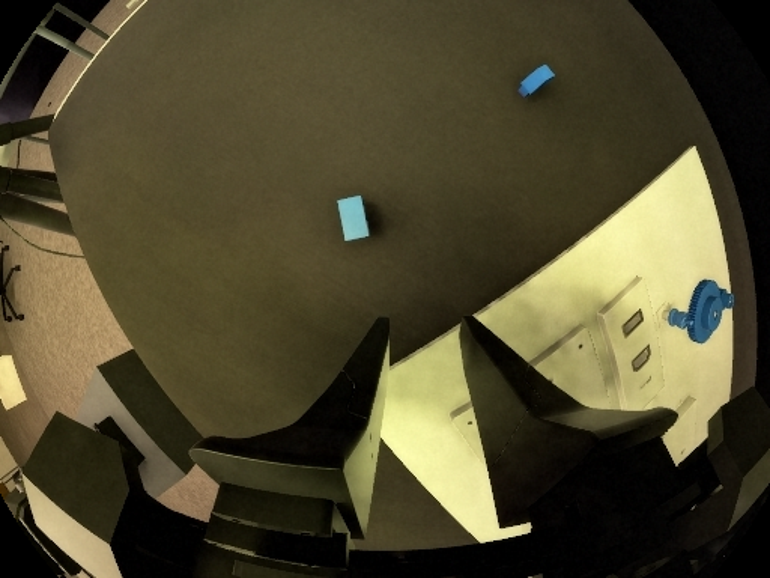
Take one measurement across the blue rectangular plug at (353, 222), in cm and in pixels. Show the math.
Physical size: about 2.2 cm
Endpoints: (349, 197), (357, 239)
Size in pixels = sqrt((357 - 349)^2 + (239 - 197)^2) = 43 px
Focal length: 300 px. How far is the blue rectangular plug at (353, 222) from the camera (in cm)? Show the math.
Distance from the camera = focal length * physical size / size in pixels = 300 * 2.2 / 43 = 15.3 cm
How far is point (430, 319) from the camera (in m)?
0.181
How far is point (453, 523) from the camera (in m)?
0.211
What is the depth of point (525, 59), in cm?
15.4
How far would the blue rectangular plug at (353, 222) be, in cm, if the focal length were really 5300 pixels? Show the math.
Distance from the camera = focal length * physical size / size in pixels = 5300 * 2.2 / 43 = 271.2 cm
